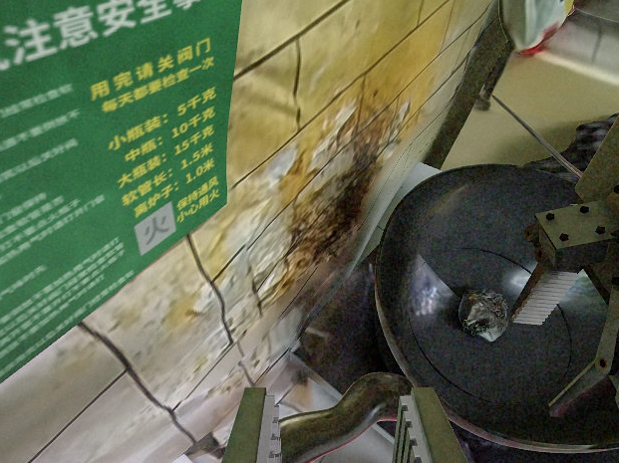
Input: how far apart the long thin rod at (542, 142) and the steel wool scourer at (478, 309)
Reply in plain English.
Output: The estimated distance from the steel wool scourer at (478, 309) to the long thin rod at (542, 142) is 179 mm.
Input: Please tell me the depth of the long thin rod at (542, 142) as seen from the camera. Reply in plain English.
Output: The depth of the long thin rod at (542, 142) is 415 mm.
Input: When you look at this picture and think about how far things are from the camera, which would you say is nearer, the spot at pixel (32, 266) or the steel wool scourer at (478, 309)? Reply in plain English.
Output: Between the spot at pixel (32, 266) and the steel wool scourer at (478, 309), the lens is nearest to the spot at pixel (32, 266).
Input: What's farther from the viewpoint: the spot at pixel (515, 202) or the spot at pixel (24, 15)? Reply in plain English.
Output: Of the two, the spot at pixel (515, 202) and the spot at pixel (24, 15), the farther is the spot at pixel (515, 202).
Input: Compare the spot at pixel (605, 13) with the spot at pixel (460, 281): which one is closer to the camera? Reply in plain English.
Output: Looking at the spot at pixel (605, 13) and the spot at pixel (460, 281), what sits nearer the lens is the spot at pixel (460, 281).
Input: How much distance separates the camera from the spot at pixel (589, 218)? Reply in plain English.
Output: The picture puts the spot at pixel (589, 218) at a depth of 203 mm.
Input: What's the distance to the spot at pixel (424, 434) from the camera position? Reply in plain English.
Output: The estimated depth of the spot at pixel (424, 434) from the camera is 82 mm.
